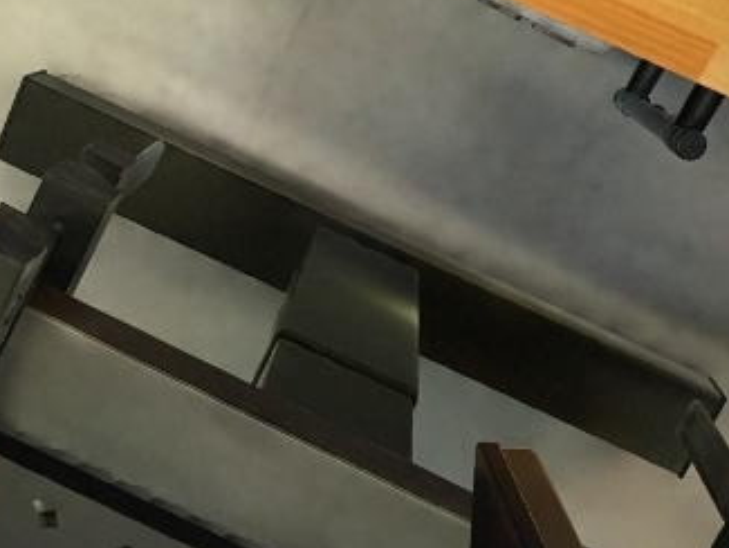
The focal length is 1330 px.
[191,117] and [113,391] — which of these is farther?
[191,117]

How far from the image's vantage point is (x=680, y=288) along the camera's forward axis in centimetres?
110.5

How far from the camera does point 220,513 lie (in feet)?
1.321

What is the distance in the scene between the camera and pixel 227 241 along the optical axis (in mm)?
1056

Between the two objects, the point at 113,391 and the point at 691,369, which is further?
the point at 691,369

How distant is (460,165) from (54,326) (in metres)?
0.726

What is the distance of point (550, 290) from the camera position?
3.642 feet

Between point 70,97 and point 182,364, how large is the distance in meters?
0.676

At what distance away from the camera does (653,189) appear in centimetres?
108.7

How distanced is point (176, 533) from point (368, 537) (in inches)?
2.27

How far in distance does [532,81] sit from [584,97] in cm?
4.2

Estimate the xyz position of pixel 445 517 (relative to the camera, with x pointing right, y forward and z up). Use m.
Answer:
(0.023, 0.400, -0.072)

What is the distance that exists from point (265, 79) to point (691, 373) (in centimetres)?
41.7

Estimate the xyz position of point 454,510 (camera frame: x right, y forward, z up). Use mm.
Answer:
(26, 401, -70)

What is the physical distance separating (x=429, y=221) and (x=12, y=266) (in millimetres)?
776

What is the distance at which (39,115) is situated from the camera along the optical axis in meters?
1.038

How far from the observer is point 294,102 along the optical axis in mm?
1083

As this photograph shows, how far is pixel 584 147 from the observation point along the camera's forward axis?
108.2 centimetres

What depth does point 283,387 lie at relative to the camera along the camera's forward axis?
26.56 inches

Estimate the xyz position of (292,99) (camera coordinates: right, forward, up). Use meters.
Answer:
(-0.059, 1.083, 0.143)
